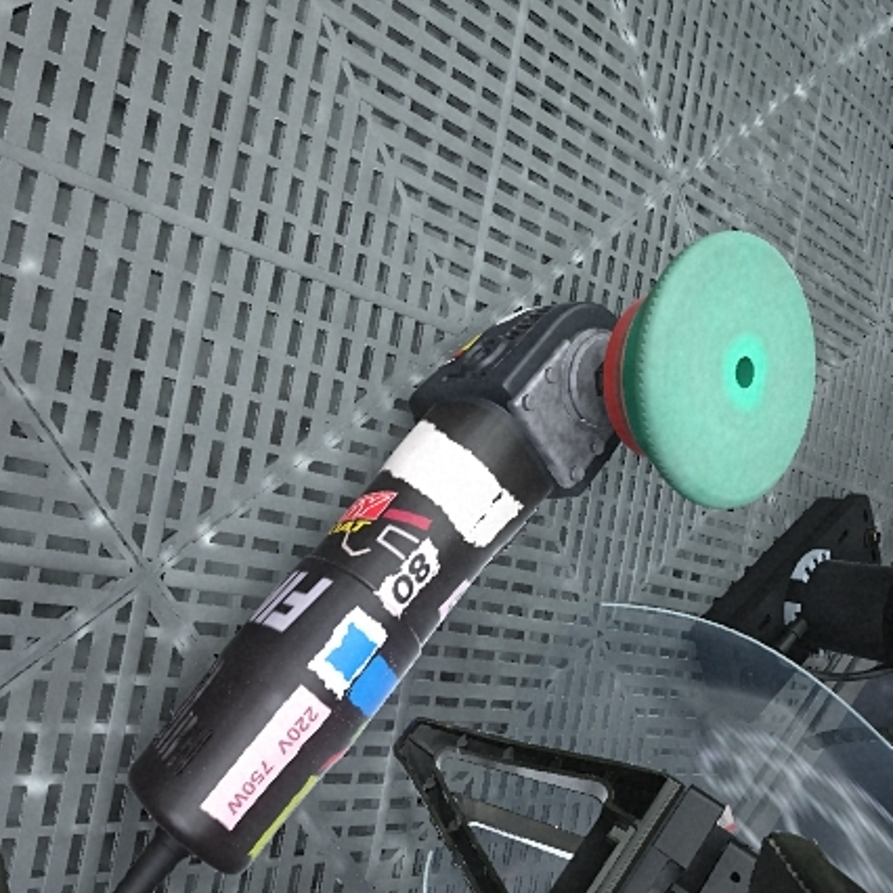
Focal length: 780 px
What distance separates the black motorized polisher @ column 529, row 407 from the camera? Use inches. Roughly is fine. 13
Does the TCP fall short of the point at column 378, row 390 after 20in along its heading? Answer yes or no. No.
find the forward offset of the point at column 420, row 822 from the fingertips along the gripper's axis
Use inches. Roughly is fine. 8
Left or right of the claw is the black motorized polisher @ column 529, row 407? right
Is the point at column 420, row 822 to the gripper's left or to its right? right
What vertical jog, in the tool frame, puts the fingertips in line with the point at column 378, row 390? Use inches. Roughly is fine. down by 2
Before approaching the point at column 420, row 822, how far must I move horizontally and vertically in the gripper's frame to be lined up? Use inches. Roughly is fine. right by 1 and down by 10
